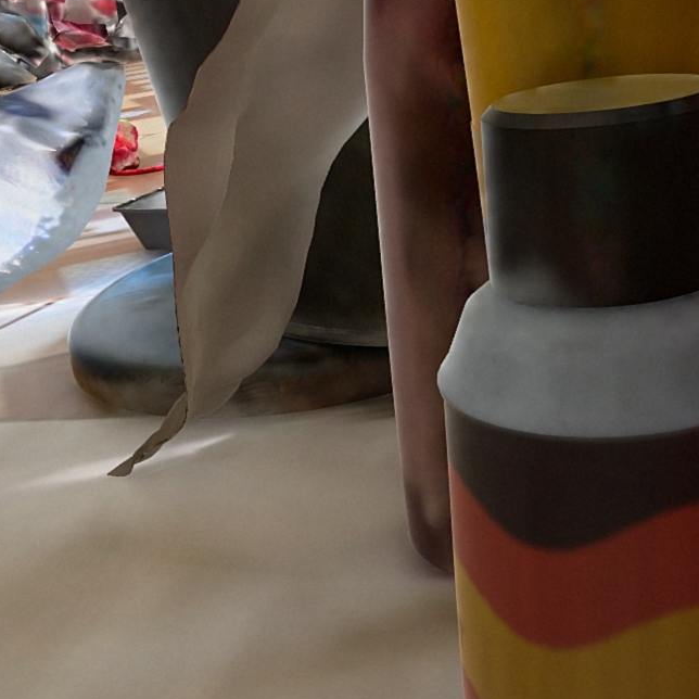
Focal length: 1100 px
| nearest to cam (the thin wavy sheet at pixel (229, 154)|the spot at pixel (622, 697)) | spot at pixel (622, 697) |
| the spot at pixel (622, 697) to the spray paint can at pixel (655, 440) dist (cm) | 5.1 |
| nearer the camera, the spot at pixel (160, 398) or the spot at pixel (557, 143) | spot at pixel (557, 143) |
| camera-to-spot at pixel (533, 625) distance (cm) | 19.8 |
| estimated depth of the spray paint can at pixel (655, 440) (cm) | 17.8 |
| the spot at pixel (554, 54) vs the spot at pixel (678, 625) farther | spot at pixel (554, 54) |
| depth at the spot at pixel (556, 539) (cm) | 18.9 |
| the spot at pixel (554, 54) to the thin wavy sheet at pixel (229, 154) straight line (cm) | 17.1 |
